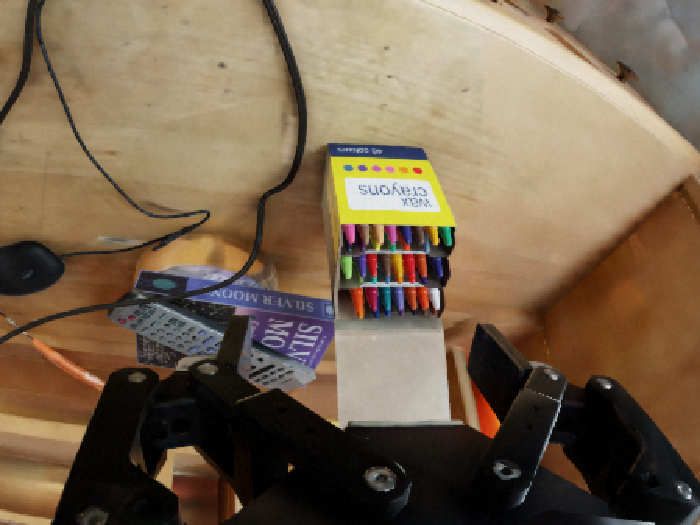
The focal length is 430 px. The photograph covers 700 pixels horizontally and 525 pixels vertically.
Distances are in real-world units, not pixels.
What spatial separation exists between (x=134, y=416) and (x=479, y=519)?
0.075 metres

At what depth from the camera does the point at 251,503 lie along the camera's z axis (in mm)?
69

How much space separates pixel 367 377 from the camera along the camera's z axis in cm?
26.4

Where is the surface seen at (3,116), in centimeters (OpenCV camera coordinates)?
(-22.7, -11.1, 21.8)

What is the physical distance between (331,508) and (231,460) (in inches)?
1.77

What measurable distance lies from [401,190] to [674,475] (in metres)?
0.225

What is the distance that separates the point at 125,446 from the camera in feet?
0.239

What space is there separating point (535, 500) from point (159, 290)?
0.294 metres

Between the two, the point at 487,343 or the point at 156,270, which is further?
the point at 156,270

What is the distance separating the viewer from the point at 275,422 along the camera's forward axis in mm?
82

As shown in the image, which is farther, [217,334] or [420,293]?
[217,334]

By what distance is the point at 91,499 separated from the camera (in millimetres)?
58

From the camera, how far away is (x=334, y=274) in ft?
0.902

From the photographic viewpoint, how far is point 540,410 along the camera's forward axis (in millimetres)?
95

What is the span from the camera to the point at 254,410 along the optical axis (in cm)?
8.4

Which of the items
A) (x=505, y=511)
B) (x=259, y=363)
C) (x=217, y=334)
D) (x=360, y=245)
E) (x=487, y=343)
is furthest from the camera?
(x=259, y=363)

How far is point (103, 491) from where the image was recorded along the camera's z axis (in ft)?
0.197

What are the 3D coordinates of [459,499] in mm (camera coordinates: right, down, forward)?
(23, 44, 73)

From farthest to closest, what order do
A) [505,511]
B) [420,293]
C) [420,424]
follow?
[420,293] > [420,424] > [505,511]

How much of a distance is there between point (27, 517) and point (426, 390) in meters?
0.342

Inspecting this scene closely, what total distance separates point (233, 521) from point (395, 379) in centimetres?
21.0

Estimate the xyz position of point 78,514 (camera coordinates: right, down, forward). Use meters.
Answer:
(-0.044, 0.042, 0.053)
